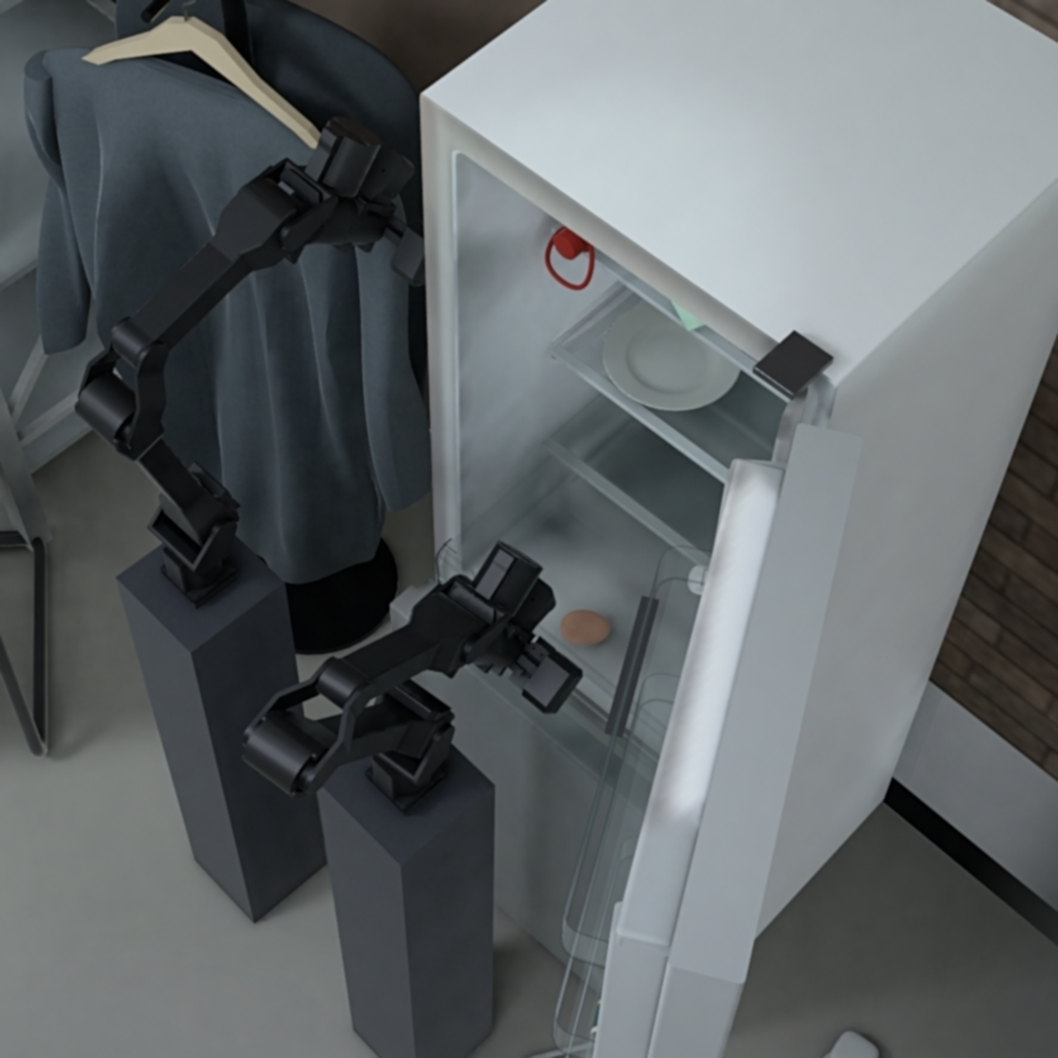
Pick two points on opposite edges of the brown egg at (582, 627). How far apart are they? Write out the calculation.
Real size ≈ 5.9 cm
Opposite edges: (560, 627), (609, 627)
Size in the image = 609 − 560 = 49 px
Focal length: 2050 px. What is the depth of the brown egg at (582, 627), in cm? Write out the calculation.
Depth = focal length × real size ÷ size in the image = 2050 × 5.9 ÷ 49 = 246.8 cm
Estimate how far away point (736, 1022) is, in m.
2.949
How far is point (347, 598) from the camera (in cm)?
329.7
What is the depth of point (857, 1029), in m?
2.946
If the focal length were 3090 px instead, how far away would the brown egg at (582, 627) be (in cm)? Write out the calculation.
Depth = focal length × real size ÷ size in the image = 3090 × 5.9 ÷ 49 = 372.1 cm
